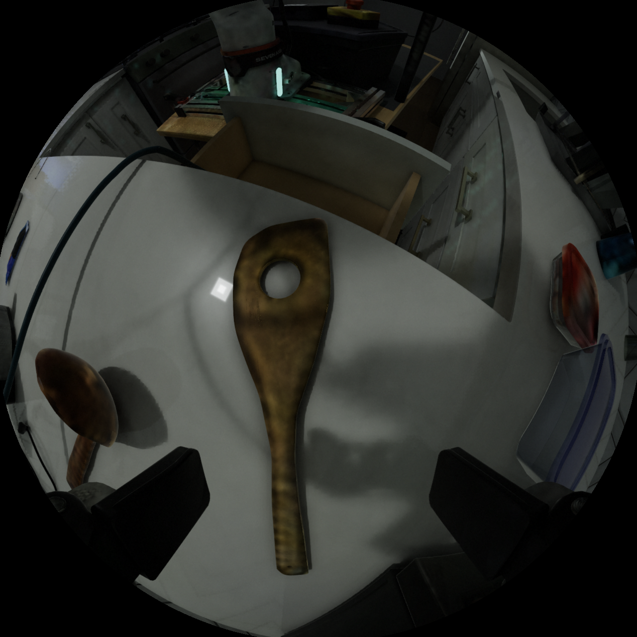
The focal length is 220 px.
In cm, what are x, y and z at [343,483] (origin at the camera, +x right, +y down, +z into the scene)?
(1.7, 11.4, 12.4)

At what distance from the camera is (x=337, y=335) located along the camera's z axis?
0.439 ft

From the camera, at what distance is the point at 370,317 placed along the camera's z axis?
135mm

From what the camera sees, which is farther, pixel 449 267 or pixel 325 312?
pixel 449 267

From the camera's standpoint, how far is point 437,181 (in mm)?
237

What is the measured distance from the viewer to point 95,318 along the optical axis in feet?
0.419

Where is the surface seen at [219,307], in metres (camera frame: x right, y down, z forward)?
(-0.063, -0.007, 0.133)

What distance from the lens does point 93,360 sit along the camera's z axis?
0.124 meters

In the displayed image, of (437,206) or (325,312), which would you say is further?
(437,206)

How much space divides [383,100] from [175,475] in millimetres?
742

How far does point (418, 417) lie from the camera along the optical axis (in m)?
0.130

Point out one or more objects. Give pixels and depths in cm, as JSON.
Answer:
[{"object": "brown wooden ladle", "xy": [79, 392], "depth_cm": 7.0}, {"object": "wooden turner", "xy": [280, 332], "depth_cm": 12.4}, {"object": "dark teal cable", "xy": [120, 168], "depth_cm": 12.3}]

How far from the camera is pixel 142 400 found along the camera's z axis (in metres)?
0.124

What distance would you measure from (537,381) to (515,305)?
3.25 inches

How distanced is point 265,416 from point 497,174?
47.1cm

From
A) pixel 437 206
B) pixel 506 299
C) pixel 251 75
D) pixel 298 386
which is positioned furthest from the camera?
pixel 437 206

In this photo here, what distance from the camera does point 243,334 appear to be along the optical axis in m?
0.123

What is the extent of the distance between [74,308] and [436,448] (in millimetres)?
347
